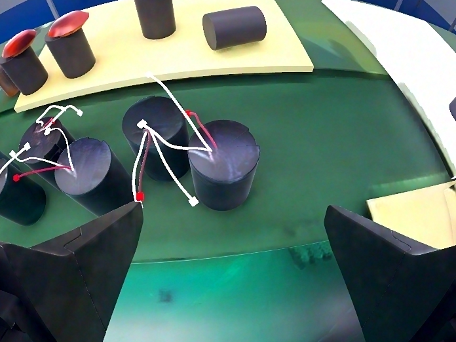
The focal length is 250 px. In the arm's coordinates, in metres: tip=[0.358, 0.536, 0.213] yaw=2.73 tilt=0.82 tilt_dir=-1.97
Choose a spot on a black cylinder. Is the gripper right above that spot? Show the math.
Black cylinder: at (82, 160)
Going straight down, the gripper lands at: (223, 260)
Offset right in the image ≈ -0.160 m
Offset up in the image ≈ 0.092 m
Image right, in the arm's axes = (cos(yaw), sin(yaw)) = (cos(2.73), sin(2.73)) = (-0.916, 0.400)
Image up, in the arm's axes = (-sin(yaw), cos(yaw)) = (-0.400, -0.916)
Move = offset right × image right + offset up × image up = -0.160 × (-0.916, 0.400) + 0.092 × (-0.400, -0.916) = (0.110, -0.148) m
Target = tip + move = (0.358, 0.536) + (0.110, -0.148) = (0.468, 0.388) m
Distance to move = √(0.110² + (-0.148)²) = 0.184 m
Lined up (within 0.02 m)? 0.184 ≥ 0.02, so no
